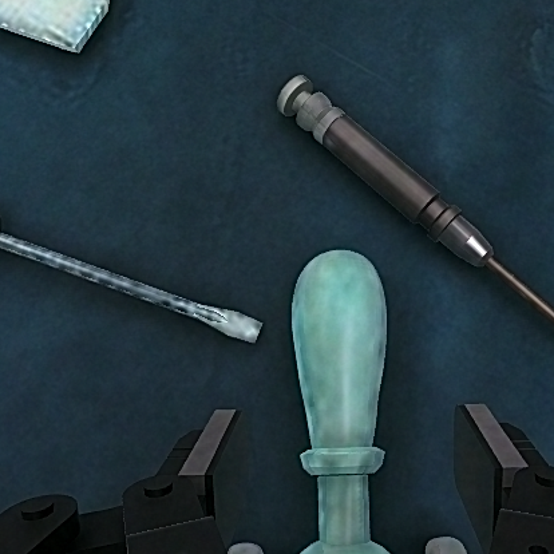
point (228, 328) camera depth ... 221 mm.
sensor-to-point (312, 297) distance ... 194 mm.
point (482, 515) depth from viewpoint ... 120 mm.
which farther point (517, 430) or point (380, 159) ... Point (380, 159).
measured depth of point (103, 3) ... 255 mm.
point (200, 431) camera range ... 147 mm.
